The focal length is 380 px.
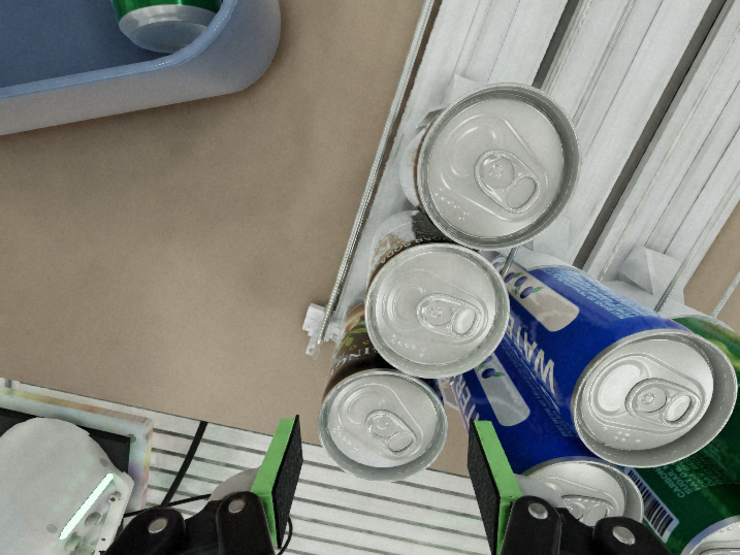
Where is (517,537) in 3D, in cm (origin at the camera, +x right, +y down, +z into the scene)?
(3.5, 6.3, 9.1)

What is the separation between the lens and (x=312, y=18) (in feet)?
0.738

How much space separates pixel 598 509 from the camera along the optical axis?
0.140 metres

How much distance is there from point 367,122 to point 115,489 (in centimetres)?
51.6

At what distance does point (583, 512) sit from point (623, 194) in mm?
190

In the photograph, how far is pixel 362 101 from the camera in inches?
9.29

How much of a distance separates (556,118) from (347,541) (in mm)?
565

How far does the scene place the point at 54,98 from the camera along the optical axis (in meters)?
0.174

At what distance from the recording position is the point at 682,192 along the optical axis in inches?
9.29

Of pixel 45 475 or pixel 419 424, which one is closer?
pixel 419 424

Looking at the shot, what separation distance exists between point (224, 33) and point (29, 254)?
23.0cm

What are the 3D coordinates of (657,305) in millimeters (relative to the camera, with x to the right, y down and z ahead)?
(136, 14, 181)

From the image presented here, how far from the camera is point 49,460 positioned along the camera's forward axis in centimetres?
40.5

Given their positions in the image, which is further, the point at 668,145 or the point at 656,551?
the point at 668,145

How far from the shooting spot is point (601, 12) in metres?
0.212

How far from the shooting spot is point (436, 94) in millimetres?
225

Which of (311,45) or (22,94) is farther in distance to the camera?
(311,45)
